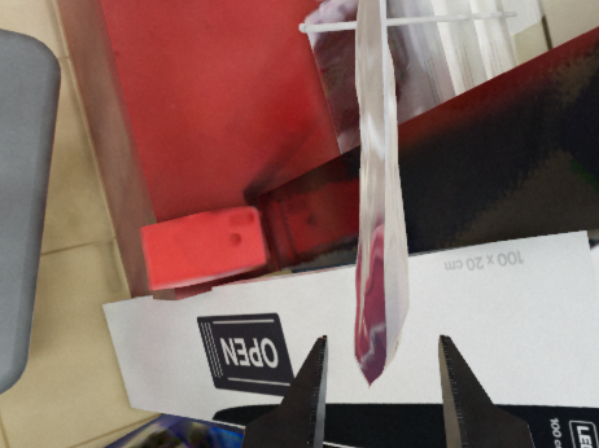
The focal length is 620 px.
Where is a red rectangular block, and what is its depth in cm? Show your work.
Position in the image: (180, 238)
Opposite edges: (144, 259), (262, 235)
Apparent span = sqrt((262 - 144)^2 + (259 - 235)^2) = 120 px
Actual span: about 16.2 cm
Distance from the camera = focal length * actual span / apparent span = 620 * 16.2 / 120 = 83.7 cm
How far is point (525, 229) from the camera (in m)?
0.449
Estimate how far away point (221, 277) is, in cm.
85.8
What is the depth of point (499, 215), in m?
0.469
